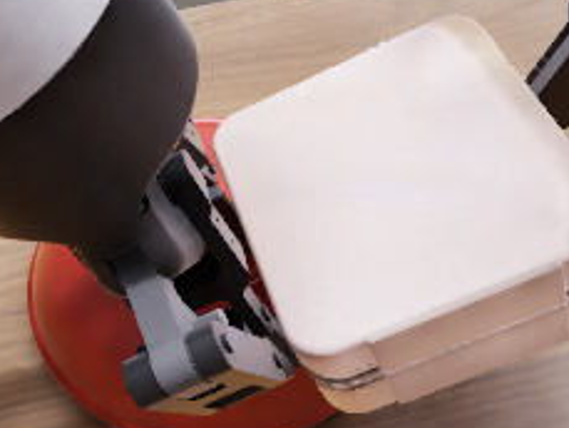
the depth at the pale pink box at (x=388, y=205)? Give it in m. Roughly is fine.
Around 0.28 m.
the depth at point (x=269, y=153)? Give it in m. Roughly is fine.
Around 0.30 m.
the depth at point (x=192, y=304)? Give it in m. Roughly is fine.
Around 0.25 m.
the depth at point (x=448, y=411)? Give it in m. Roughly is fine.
Around 0.37 m.
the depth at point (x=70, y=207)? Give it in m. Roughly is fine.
Around 0.19 m.
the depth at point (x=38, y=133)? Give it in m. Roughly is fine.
Around 0.17 m.
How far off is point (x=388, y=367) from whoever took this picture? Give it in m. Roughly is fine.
Around 0.28 m.
